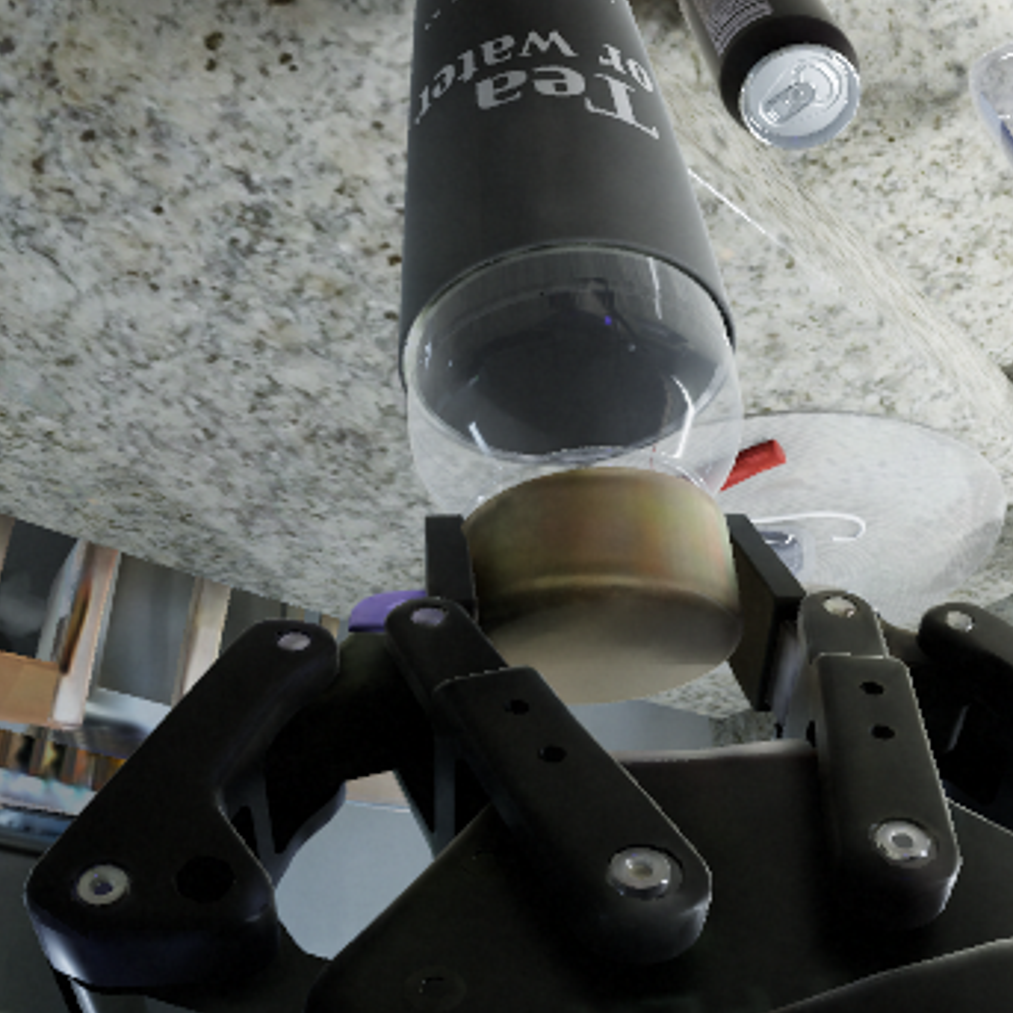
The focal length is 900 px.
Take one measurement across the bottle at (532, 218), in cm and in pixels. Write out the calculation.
Real size ≈ 6.3 cm
Edges: (404, 229), (699, 204)
Size in the image = √((699 − 404)² + (229 − 204)²) = 296 px
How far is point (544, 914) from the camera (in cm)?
7.6
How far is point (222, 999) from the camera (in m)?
0.071
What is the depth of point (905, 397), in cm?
51.8
